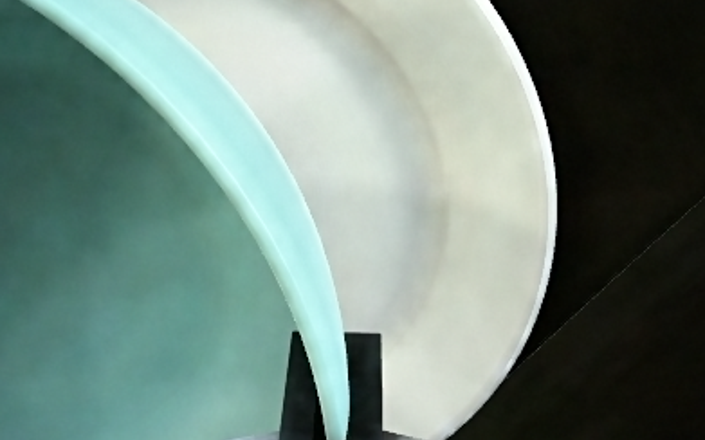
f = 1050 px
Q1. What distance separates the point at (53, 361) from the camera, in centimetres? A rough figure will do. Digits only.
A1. 24

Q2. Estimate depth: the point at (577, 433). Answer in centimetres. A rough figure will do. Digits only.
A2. 113

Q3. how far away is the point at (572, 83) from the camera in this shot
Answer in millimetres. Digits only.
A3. 251

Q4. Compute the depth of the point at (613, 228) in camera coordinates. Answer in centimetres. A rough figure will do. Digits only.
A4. 27

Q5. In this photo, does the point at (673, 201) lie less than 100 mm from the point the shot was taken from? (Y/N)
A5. N

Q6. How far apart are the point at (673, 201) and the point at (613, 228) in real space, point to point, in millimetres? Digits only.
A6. 16

